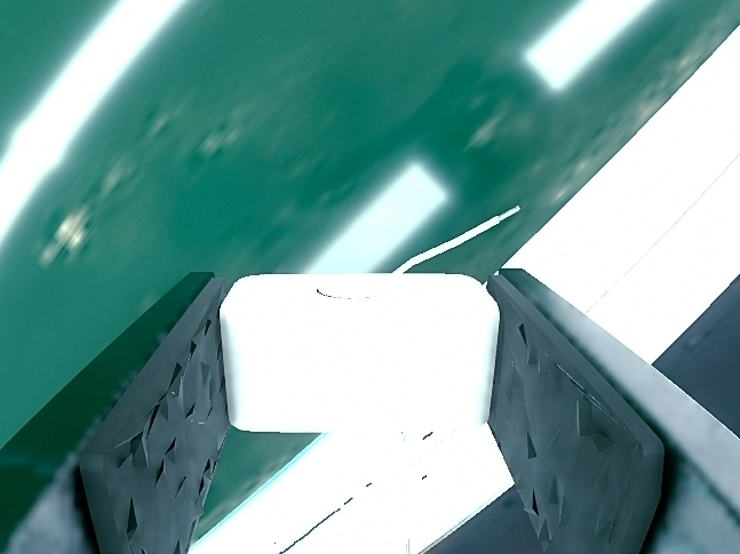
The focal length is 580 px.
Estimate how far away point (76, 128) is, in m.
0.109
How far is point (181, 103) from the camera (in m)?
0.107
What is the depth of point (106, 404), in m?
0.046
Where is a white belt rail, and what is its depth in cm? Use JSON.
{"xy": [685, 147], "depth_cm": 10.3}
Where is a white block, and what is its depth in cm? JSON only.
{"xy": [328, 377], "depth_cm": 7.7}
